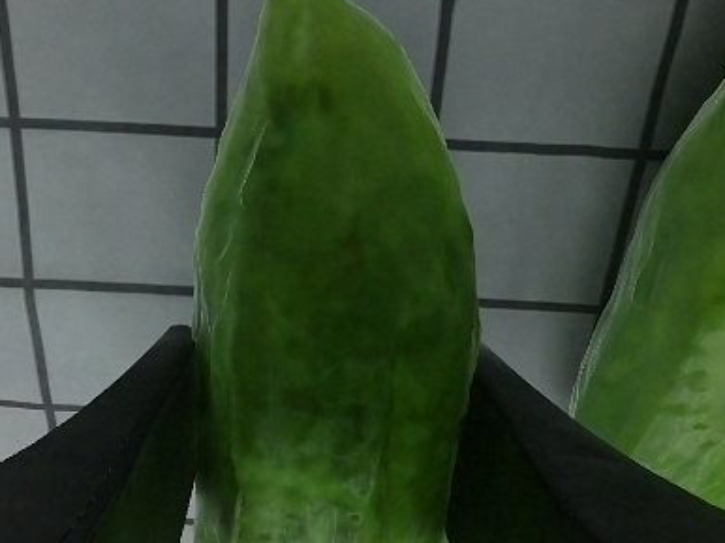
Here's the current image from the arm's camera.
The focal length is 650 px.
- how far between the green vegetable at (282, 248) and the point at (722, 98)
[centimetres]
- 9.4 centimeters.
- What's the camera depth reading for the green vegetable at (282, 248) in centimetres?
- 7.8 centimeters.
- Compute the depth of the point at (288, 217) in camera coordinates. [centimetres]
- 7.7 centimeters.
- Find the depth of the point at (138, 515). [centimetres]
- 7.7 centimeters.
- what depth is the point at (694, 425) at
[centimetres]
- 13.1 centimeters.
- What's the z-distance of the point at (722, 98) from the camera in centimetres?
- 12.6 centimeters.
